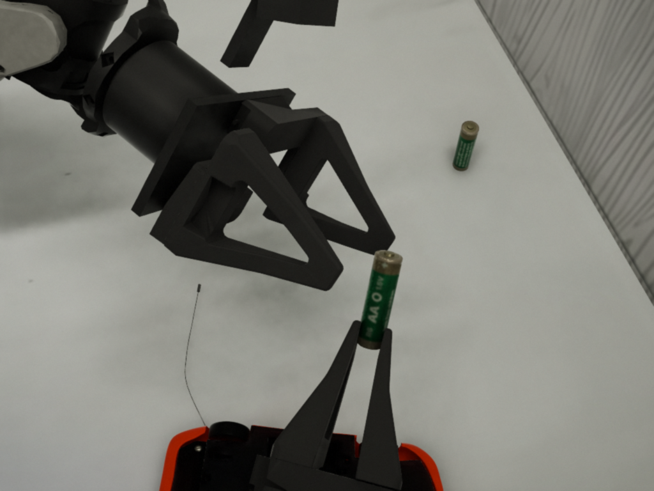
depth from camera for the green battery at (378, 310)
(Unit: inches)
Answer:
about 15.6 inches
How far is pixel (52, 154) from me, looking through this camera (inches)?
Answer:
about 26.7 inches
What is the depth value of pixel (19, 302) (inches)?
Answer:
about 23.7 inches
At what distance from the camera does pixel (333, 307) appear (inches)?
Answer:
about 23.9 inches
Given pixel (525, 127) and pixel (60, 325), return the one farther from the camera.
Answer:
pixel (525, 127)
